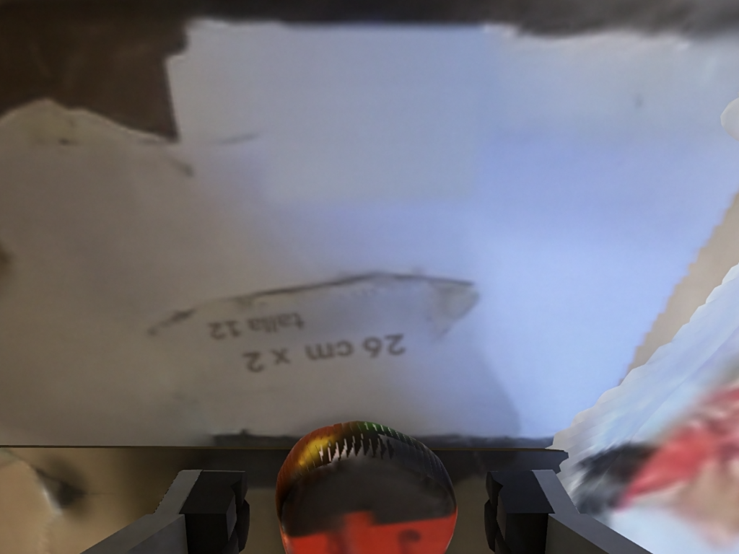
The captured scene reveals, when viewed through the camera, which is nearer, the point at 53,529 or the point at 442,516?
the point at 442,516

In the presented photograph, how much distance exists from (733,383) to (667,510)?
1.51 inches

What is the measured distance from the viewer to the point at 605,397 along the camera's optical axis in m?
0.120

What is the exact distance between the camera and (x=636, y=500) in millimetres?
130

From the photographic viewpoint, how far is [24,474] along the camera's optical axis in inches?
5.11

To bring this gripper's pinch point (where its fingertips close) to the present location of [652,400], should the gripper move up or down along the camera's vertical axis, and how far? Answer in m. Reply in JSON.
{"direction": "up", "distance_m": 0.023}

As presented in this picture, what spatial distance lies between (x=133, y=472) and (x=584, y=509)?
11.4 cm

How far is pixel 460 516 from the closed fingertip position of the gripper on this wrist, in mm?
30

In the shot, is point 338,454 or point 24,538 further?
point 24,538

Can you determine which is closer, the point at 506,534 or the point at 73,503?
the point at 506,534

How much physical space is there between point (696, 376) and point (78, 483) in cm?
15.0

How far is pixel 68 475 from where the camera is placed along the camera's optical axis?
130mm

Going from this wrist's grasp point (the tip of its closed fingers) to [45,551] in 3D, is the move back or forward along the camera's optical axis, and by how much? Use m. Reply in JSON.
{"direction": "forward", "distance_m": 0.019}

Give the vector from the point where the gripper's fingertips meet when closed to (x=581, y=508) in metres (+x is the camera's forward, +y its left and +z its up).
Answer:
(0.009, -0.054, -0.008)

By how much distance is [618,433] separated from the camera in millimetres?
122

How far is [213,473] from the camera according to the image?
115 mm

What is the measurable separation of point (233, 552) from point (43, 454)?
2.24 inches

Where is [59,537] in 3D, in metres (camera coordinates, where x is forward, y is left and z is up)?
(0.139, 0.083, -0.070)

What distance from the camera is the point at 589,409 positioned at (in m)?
0.121

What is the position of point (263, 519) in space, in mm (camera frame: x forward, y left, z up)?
(136, 28, -63)

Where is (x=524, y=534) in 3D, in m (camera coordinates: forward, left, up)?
(0.103, -0.031, -0.051)

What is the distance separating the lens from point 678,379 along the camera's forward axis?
0.115 metres

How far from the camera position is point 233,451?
0.126m

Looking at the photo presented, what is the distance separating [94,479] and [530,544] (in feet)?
0.345

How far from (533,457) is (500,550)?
0.026 metres
